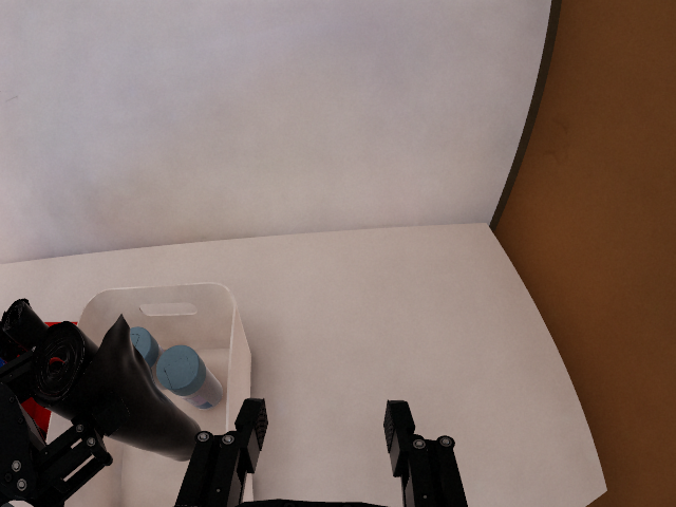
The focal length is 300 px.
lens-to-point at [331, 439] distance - 10.8 inches.
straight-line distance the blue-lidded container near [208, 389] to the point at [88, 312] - 6.6 inches.
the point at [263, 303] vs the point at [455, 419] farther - The point at [263, 303].
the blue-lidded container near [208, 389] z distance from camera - 10.5 inches.
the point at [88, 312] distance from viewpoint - 9.9 inches.
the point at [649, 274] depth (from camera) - 7.9 inches.
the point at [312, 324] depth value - 14.9 inches.
